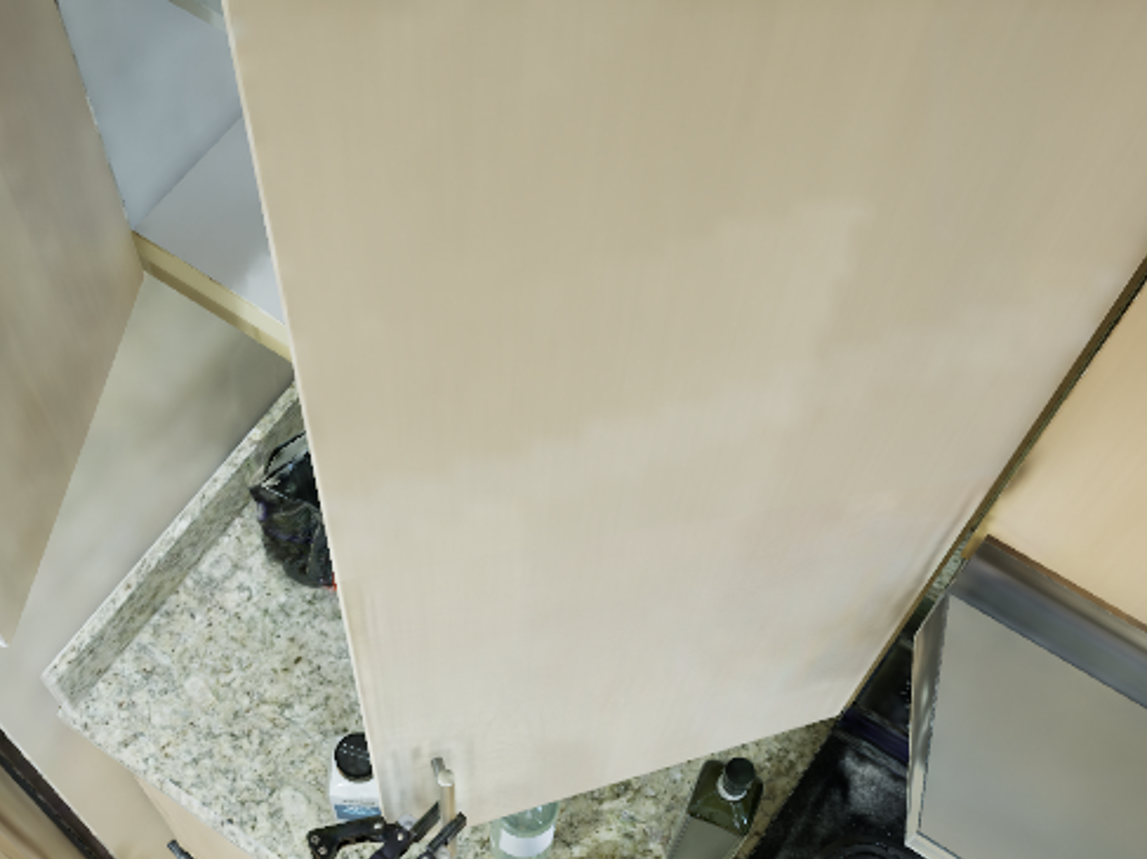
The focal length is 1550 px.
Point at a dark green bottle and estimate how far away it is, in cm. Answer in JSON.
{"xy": [693, 841], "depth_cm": 176.6}
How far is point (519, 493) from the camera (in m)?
0.758
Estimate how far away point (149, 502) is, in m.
1.880
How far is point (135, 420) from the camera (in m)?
1.736
